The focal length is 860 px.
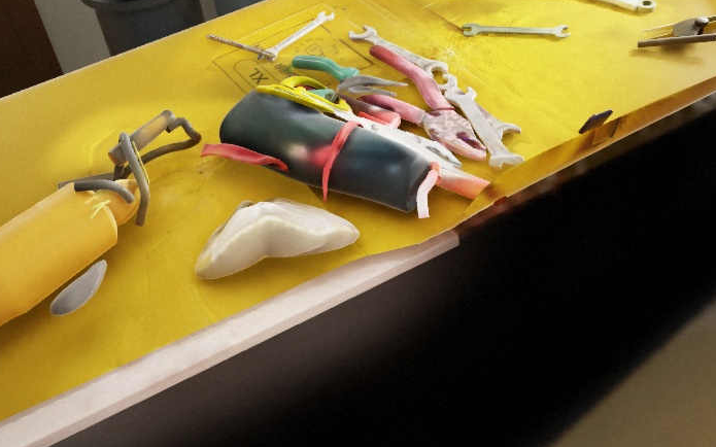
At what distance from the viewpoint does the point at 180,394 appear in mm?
711

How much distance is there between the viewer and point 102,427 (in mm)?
686

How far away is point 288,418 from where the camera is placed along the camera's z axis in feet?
2.634

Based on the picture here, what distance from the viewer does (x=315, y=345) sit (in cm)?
76.2

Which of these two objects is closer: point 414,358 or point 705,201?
point 414,358

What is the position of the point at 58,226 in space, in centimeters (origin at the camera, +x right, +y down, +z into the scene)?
(-25.1, 0.2, 71.8)

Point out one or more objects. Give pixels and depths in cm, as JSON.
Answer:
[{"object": "yellow handled scissors", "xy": [344, 109], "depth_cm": 84.9}, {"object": "off-white crumpled mound", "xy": [269, 239], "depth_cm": 73.0}, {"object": "small open end wrench", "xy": [555, 30], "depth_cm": 95.7}, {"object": "pink handled pliers", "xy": [437, 121], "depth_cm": 85.3}]

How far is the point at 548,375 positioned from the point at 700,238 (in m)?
0.233

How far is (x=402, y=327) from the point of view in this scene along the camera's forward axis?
0.810 m

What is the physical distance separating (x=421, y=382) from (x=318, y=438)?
4.72 inches

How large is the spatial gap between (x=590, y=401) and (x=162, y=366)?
0.617 meters

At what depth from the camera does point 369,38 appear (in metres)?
0.983

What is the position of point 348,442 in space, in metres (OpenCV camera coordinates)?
(-0.009, 0.223, 0.876)

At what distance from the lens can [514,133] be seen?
2.768ft

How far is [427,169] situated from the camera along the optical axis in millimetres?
770

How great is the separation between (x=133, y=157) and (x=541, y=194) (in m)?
0.373

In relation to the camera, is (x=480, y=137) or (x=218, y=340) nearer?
(x=218, y=340)

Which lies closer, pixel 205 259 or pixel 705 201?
pixel 205 259
